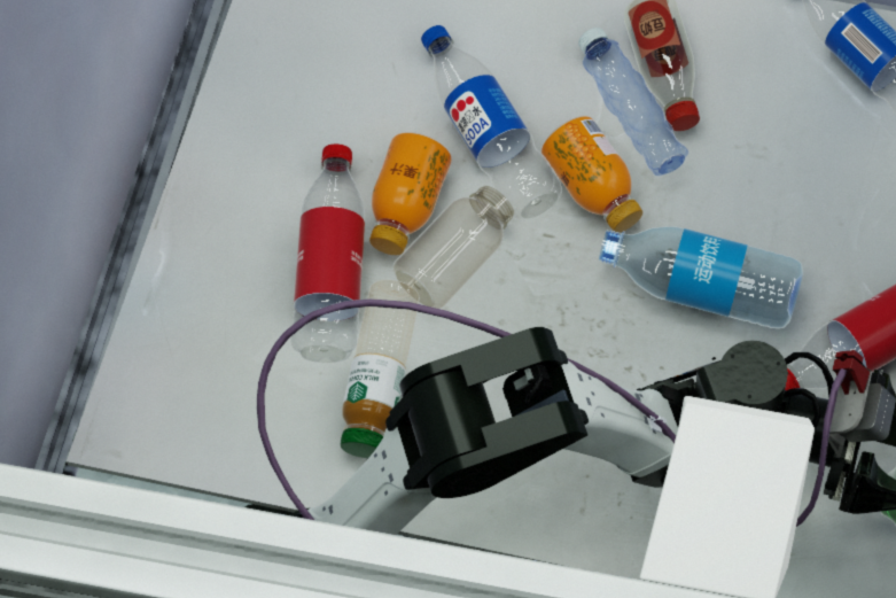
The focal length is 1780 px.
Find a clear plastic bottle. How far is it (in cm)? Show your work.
Location: (870, 62)
Edges: (852, 71), (893, 29)
Size in pixels = √((893 - 852)² + (71 - 29)²) = 59 px
Actual size ≈ 6.1 cm
Depth = focal length × actual size / size in pixels = 1780 × 6.1 / 59 = 184.0 cm
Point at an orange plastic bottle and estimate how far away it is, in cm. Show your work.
Location: (417, 177)
Edges: (393, 227), (427, 135)
Size in pixels = √((427 - 393)² + (227 - 135)²) = 98 px
Actual size ≈ 10.2 cm
Depth = focal length × actual size / size in pixels = 1780 × 10.2 / 98 = 185.3 cm
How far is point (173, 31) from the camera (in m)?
1.924
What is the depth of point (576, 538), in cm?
169.8
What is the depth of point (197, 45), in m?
1.953
